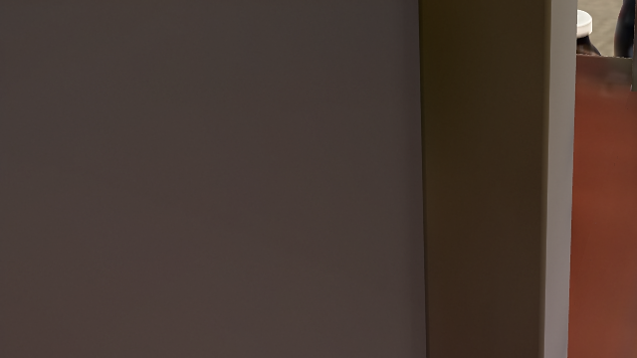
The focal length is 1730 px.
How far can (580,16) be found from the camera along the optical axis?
1.372 meters

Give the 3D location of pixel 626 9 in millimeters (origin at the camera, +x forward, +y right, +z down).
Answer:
(1317, 234, -129)

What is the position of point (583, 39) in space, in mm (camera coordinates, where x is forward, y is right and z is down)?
(1369, 210, -111)

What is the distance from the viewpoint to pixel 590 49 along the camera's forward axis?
1376 mm

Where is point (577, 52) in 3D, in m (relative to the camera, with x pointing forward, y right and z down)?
(1.369, 0.205, -0.100)

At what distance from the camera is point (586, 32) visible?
136.4 cm

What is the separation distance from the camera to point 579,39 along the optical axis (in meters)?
1.367

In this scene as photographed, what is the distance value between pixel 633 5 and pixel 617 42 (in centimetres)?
3.4

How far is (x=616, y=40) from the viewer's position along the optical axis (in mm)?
1332

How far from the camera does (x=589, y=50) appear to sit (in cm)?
137.5

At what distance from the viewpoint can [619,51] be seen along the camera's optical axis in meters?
1.329

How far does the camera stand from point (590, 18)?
1.368m

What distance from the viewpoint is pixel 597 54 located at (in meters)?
1.381
